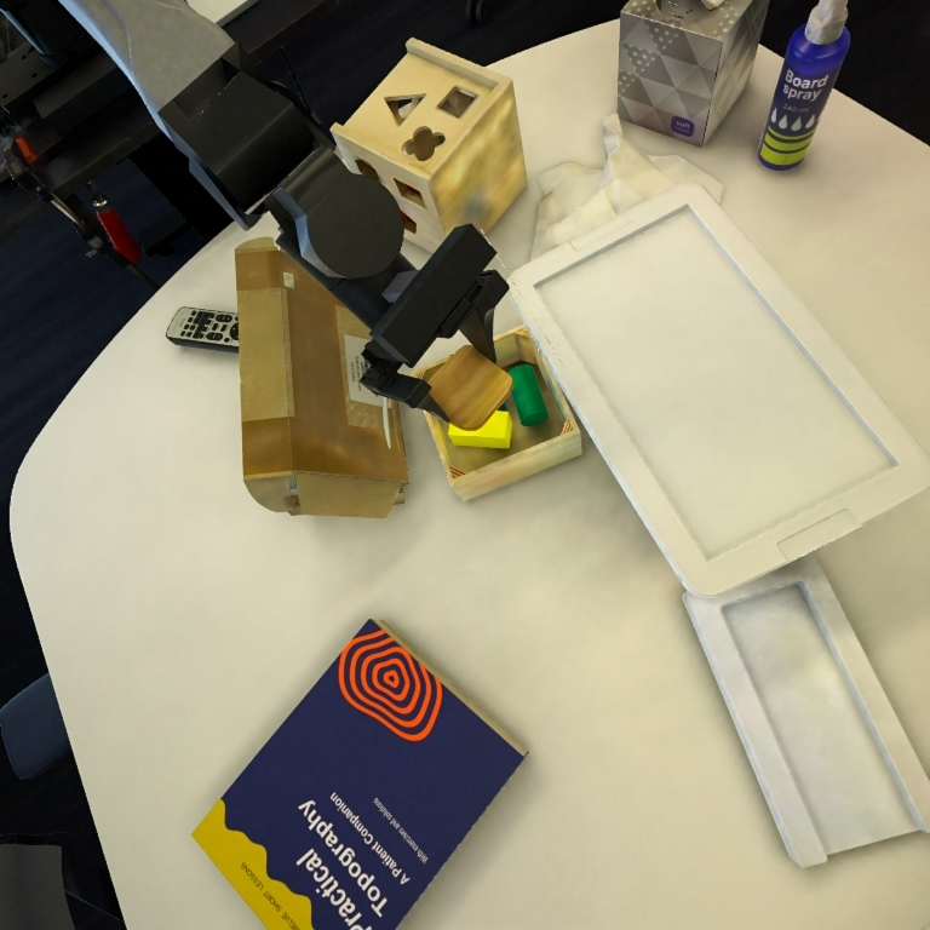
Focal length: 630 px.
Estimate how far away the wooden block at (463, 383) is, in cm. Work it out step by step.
Real size: about 6.5 cm
Endpoints: (443, 364), (494, 412)
Apparent size = sqrt((494 - 443)^2 + (412 - 364)^2) = 70 px
Depth = focal length * real size / apparent size = 630 * 6.5 / 70 = 58.5 cm
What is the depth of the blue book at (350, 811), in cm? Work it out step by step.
Real size: about 24.8 cm
Endpoints: (260, 921), (455, 685)
Apparent size = sqrt((455 - 260)^2 + (921 - 685)^2) = 306 px
Depth = focal length * real size / apparent size = 630 * 24.8 / 306 = 51.1 cm
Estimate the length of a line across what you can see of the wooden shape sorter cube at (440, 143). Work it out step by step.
Real size: about 19.0 cm
Endpoints: (377, 87), (510, 204)
Apparent size = sqrt((510 - 377)^2 + (204 - 87)^2) = 177 px
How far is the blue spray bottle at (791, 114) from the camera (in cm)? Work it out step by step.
Real size: about 13.6 cm
Endpoints: (770, 169), (819, 44)
Apparent size = sqrt((819 - 770)^2 + (169 - 44)^2) = 134 px
Depth = focal length * real size / apparent size = 630 * 13.6 / 134 = 63.9 cm
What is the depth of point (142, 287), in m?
1.856
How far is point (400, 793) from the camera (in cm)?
53.1
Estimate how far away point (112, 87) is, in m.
0.707
